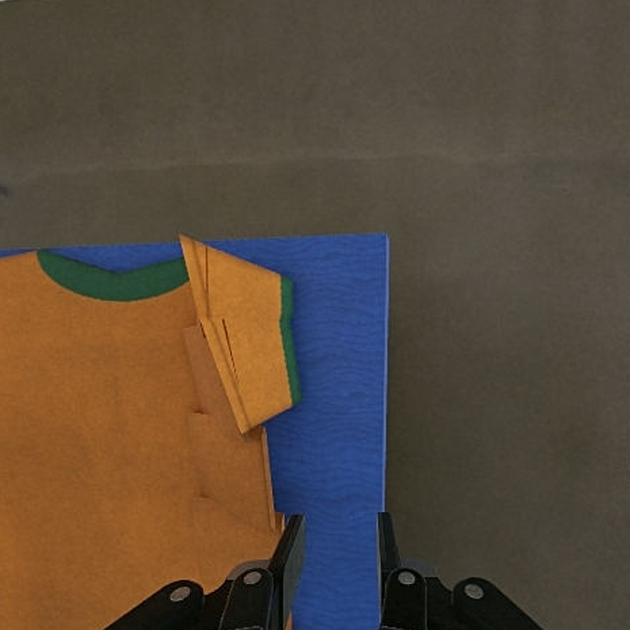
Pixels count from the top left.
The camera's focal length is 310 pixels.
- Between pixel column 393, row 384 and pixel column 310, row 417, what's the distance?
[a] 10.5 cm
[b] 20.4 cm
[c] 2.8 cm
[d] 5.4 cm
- a
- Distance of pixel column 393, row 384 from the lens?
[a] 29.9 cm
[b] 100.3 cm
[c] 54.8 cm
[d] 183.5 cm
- a
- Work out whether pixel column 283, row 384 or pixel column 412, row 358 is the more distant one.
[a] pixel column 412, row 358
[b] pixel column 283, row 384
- a
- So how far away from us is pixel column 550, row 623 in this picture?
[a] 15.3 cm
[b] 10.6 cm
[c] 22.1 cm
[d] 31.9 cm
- c
